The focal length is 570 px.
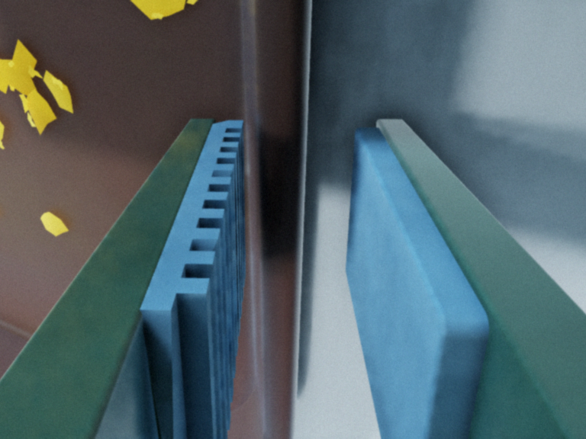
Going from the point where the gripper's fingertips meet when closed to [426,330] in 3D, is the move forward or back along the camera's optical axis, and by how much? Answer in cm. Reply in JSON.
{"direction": "back", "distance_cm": 4.2}

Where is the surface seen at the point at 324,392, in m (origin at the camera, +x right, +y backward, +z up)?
(0.008, -0.139, -0.042)

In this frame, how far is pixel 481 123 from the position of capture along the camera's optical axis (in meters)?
0.084

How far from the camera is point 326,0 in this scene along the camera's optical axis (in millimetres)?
82

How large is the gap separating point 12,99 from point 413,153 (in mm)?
89

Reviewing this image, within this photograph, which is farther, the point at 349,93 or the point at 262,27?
the point at 349,93

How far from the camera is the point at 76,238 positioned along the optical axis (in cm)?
13.6

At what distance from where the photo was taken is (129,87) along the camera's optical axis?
0.100 metres

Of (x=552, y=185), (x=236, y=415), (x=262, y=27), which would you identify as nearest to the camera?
(x=262, y=27)

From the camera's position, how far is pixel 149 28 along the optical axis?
3.57 inches

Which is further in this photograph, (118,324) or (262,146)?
(262,146)

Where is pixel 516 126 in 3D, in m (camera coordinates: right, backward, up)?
(0.031, -0.082, 0.013)

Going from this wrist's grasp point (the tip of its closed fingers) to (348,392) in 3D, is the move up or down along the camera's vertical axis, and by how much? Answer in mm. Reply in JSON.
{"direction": "down", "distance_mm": 43}

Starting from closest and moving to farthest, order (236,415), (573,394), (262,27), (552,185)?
(573,394), (262,27), (552,185), (236,415)

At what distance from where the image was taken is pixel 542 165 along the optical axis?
0.083m

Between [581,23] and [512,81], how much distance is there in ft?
0.034

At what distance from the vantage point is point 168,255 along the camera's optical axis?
0.042m

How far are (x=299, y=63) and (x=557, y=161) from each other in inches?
1.60

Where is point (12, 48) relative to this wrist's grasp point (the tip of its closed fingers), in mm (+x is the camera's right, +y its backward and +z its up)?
(-54, -24, 30)

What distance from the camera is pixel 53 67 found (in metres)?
0.105

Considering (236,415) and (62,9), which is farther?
(236,415)

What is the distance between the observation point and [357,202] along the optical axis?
0.075 meters

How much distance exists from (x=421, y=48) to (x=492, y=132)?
0.016 meters

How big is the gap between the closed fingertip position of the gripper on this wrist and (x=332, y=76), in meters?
0.021

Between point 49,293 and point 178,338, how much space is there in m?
0.135

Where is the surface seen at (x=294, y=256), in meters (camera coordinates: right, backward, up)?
(0.000, -0.085, -0.005)
